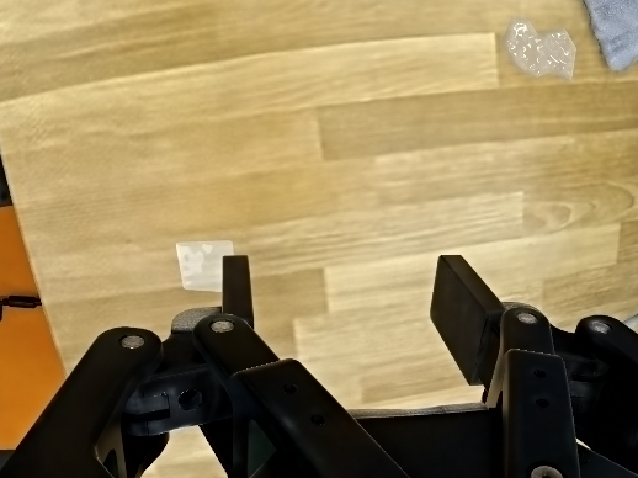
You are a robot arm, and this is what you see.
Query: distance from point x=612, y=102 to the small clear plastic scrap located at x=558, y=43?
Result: About 1.9 inches.
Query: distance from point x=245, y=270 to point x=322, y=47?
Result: About 5.5 inches.
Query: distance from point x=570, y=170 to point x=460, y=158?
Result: About 2.6 inches.
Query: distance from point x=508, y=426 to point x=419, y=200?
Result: About 8.0 inches.
